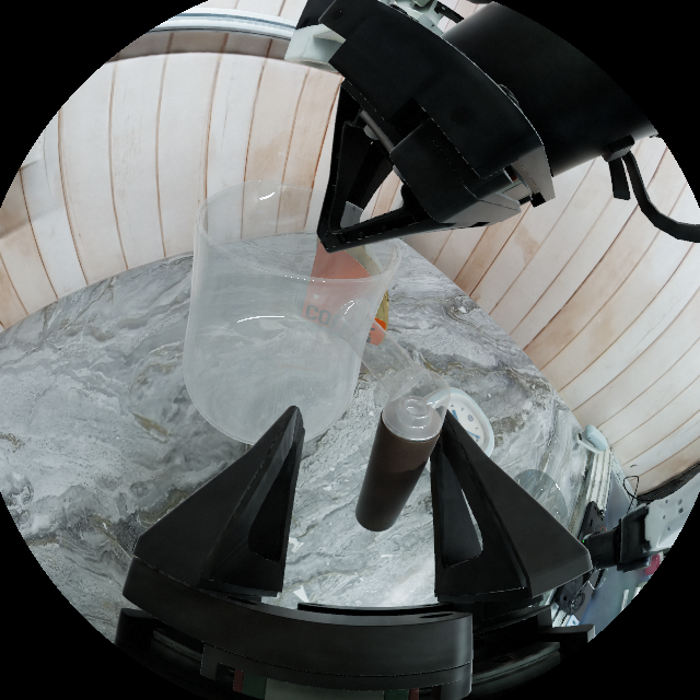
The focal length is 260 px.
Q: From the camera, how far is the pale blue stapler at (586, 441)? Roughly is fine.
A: 13 inches
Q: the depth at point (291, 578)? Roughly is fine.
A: 6 inches
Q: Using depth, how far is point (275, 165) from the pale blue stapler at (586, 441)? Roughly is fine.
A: 30 inches
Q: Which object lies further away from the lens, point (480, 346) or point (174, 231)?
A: Point (480, 346)
